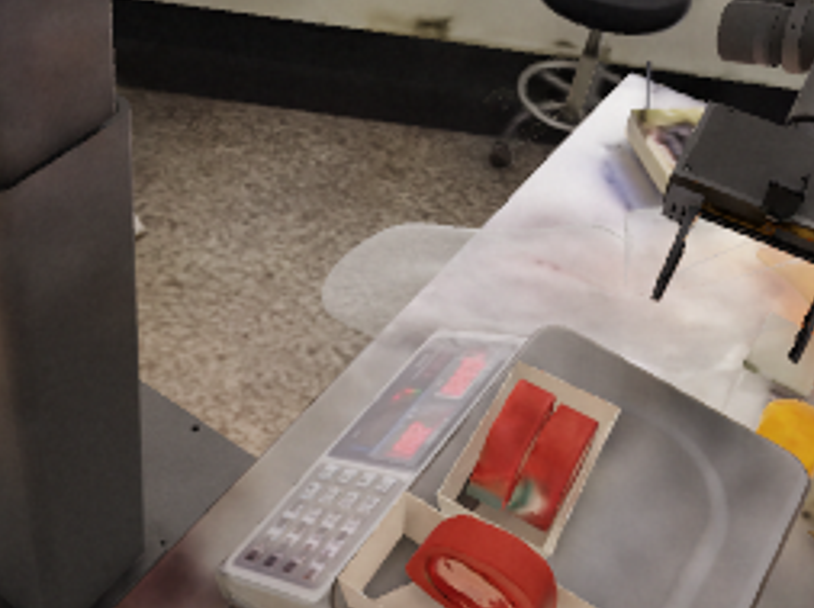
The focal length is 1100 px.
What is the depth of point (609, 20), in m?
2.218
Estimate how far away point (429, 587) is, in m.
0.711
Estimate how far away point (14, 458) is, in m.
0.991
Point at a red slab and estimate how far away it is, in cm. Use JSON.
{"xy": [558, 474], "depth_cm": 72.6}
